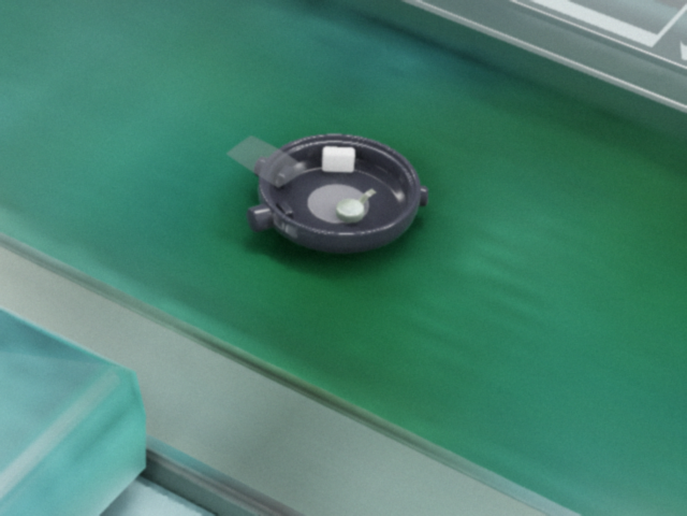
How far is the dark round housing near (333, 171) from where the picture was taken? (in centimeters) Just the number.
59.1
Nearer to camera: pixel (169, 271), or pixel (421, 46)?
pixel (169, 271)
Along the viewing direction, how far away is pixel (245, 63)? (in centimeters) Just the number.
63.5
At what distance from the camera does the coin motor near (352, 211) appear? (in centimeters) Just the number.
57.4
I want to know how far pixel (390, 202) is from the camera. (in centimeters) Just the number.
58.3
